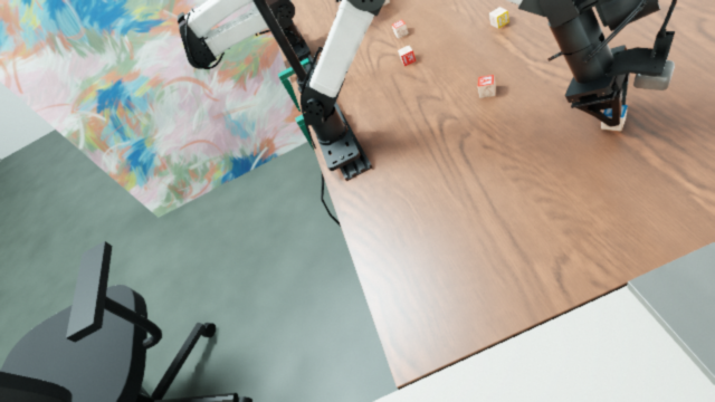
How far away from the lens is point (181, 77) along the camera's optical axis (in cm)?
188.4

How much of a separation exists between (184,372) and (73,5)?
4.699ft

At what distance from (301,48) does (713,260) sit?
3.486ft

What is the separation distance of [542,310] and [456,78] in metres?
0.561

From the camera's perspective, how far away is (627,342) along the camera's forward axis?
1.708 ft

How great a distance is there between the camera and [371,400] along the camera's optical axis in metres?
1.325

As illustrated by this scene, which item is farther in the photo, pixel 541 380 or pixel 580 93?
pixel 580 93

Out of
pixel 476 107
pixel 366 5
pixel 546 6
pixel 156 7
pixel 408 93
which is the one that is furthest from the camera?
pixel 156 7

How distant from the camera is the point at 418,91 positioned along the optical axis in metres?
0.973

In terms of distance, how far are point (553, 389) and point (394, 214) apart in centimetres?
36.4

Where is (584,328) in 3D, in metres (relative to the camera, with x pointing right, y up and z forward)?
(0.287, -0.161, 0.547)

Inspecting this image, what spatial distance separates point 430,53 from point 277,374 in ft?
3.775

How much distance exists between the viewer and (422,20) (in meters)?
1.159

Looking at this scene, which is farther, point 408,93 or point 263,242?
point 263,242

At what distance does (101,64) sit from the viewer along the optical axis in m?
1.761

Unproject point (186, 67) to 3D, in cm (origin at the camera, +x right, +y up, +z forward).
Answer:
(-73.7, 57.4, 186.1)

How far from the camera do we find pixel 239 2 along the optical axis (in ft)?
3.742

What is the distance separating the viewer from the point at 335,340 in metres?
1.498

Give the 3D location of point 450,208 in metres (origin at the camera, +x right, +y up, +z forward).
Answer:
(0.159, -0.012, 0.736)

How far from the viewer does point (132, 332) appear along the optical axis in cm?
119.7

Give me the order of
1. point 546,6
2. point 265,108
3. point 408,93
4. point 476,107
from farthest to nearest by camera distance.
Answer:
point 265,108, point 408,93, point 476,107, point 546,6

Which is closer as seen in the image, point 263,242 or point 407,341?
point 407,341

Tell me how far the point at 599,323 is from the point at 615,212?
172mm
